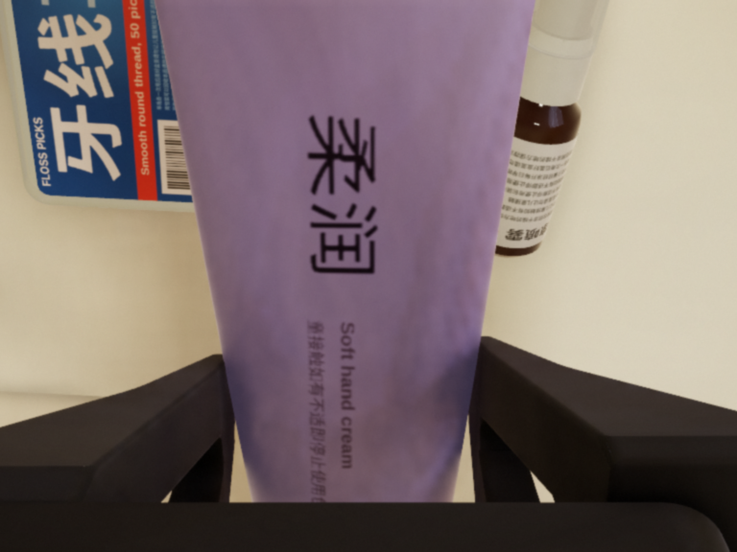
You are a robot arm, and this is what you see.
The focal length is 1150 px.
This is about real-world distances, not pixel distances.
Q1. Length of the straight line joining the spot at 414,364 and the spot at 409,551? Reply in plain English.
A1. The segment joining the spot at 414,364 and the spot at 409,551 has a length of 6.4 cm.

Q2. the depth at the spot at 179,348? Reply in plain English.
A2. Seen from the camera, the spot at 179,348 lies at a depth of 37.7 cm.

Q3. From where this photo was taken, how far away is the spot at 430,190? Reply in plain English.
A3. The spot at 430,190 has a depth from the camera of 13.9 cm.

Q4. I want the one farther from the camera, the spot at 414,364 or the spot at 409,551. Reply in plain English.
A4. Out of the spot at 414,364 and the spot at 409,551, the one further from the camera is the spot at 414,364.

